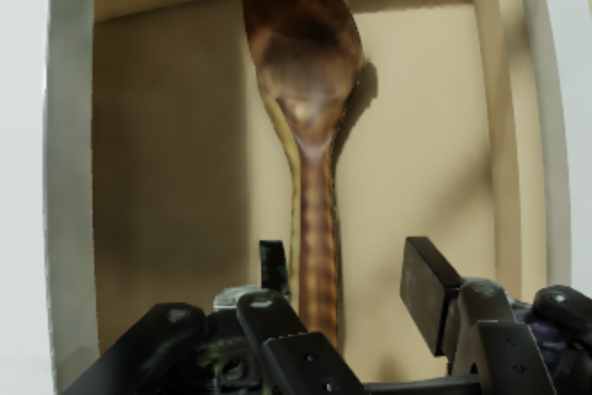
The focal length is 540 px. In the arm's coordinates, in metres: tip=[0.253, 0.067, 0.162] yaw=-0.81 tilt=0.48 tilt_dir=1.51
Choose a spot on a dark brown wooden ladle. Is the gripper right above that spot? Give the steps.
Dark brown wooden ladle: at (328, 54)
Spot straight below the gripper: (385, 238)
Offset right in the image: about -0.032 m
Offset up in the image: about 0.119 m
Image right, in the arm's axes = (cos(yaw), sin(yaw)) = (cos(-0.81), sin(-0.81)) = (0.689, -0.724)
Image up, in the arm's axes = (-sin(yaw), cos(yaw)) = (0.724, 0.689)
Move = offset right * image right + offset up * image up = -0.032 * (0.689, -0.724) + 0.119 * (0.724, 0.689) = (0.064, 0.105) m
Goal = tip + move = (0.253, 0.067) + (0.064, 0.105) = (0.317, 0.172) m
Distance to move = sqrt(0.064^2 + 0.105^2) = 0.123 m
Lined up (within 0.02 m)? 0.123 >= 0.02, so no
